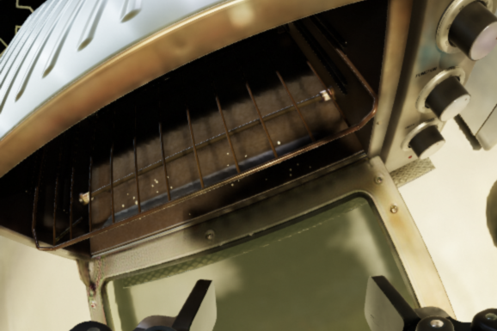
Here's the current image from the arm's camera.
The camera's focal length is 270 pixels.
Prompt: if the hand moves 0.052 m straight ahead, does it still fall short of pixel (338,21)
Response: yes

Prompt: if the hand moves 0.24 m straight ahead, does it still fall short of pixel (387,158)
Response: no

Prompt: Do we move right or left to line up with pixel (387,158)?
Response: right

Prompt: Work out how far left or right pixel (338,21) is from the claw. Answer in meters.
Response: 0.038 to the right

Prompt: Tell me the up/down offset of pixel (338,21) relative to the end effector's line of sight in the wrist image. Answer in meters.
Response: 0.156 up

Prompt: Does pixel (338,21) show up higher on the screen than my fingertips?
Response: yes

